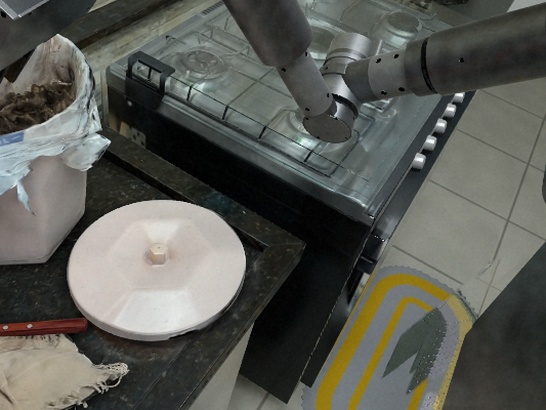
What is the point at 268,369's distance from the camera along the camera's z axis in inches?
54.56

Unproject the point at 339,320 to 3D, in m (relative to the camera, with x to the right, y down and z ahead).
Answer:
(0.136, 0.235, 1.109)

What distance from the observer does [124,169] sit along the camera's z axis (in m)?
0.830

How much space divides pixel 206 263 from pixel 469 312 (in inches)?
56.12

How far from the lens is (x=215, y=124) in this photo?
967mm

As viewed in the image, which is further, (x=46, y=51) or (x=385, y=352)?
(x=385, y=352)

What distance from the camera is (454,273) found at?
1978 mm

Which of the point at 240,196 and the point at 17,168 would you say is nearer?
the point at 17,168

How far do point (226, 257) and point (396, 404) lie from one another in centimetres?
109.5

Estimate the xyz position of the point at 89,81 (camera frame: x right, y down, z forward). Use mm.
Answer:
(-202, -136, 603)

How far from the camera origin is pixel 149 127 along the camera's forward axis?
105.9 cm

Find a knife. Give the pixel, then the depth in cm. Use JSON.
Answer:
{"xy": [33, 329], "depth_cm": 62.2}

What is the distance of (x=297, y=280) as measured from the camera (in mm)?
1104

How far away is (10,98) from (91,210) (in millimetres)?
211

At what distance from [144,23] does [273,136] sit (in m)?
0.417

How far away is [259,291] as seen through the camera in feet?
2.307

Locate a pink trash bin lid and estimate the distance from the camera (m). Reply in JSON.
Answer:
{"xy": [180, 259], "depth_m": 0.699}

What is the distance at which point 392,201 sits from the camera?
985mm

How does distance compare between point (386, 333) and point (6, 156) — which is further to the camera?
point (386, 333)
